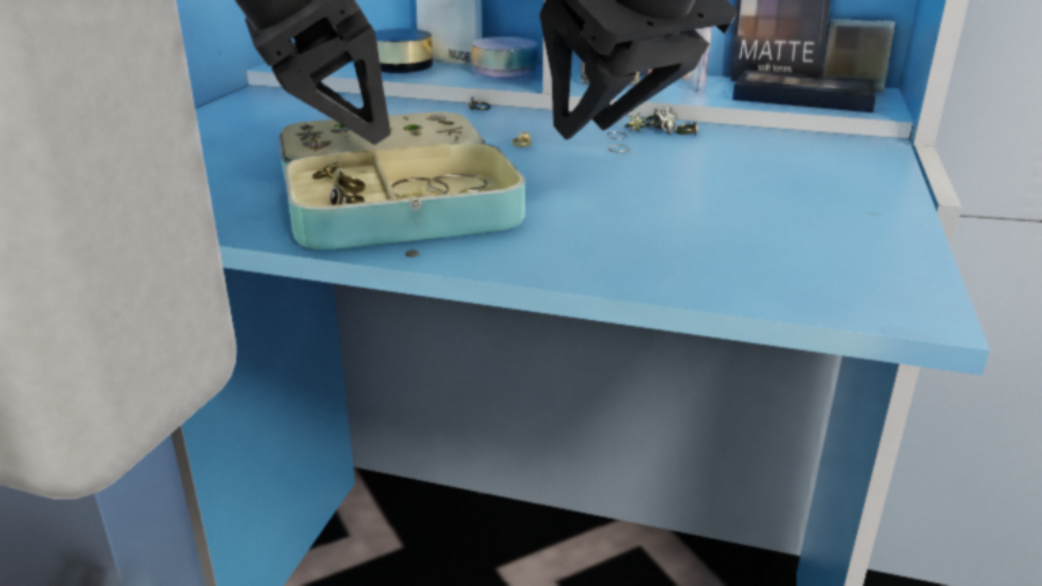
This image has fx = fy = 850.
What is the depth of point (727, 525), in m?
1.259
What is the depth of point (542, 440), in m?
1.284
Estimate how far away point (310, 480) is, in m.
1.227
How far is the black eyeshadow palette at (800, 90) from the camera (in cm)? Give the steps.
True size: about 13.1 cm
Endpoints: (734, 85), (876, 96)
Size in the image = sqrt((876 - 734)^2 + (96 - 85)^2) = 142 px
Distance = focal length * true size / size in the image = 850 * 13.1 / 142 = 78.4 cm
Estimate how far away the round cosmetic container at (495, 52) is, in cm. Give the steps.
True size: about 7.1 cm
Endpoints: (472, 52), (538, 52)
Size in the image = 538 - 472 = 66 px
Distance = focal length * true size / size in the image = 850 * 7.1 / 66 = 91.4 cm
